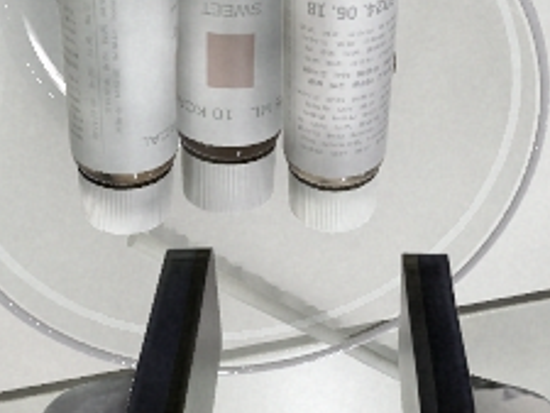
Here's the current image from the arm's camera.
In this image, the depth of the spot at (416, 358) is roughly 0.124 m.
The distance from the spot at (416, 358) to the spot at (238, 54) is 0.085 m.
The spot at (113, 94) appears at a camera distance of 0.188 m.
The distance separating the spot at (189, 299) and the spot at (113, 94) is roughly 0.068 m.
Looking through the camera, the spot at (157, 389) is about 0.121 m away.
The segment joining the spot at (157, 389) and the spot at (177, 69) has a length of 0.091 m.
